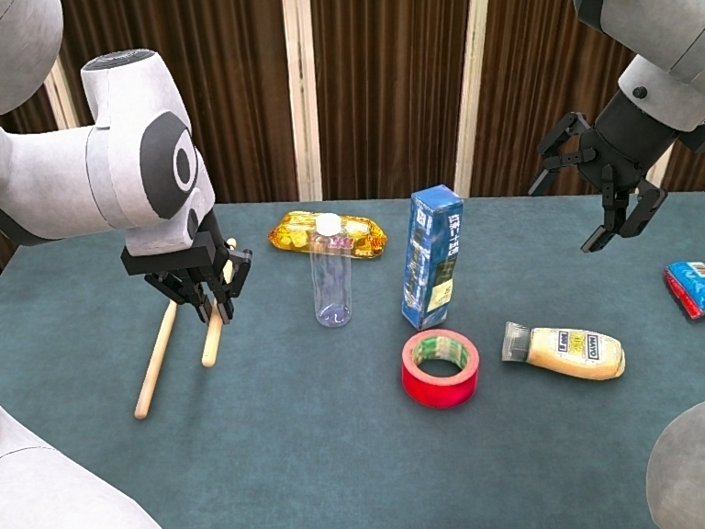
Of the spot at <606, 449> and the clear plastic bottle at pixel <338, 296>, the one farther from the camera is the clear plastic bottle at pixel <338, 296>.
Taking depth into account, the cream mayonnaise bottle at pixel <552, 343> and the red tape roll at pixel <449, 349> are one hundred thirty-nine millimetres apart.
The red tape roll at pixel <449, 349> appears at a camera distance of nine hundred forty-eight millimetres.
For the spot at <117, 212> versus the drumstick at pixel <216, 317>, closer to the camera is the spot at <117, 212>.
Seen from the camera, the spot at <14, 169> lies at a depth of five hundred seventy-three millimetres.
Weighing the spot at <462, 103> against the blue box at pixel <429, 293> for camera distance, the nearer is the blue box at pixel <429, 293>.
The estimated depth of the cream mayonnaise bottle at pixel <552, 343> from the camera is nine hundred twenty-three millimetres.
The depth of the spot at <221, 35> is one thousand three hundred eighteen millimetres.
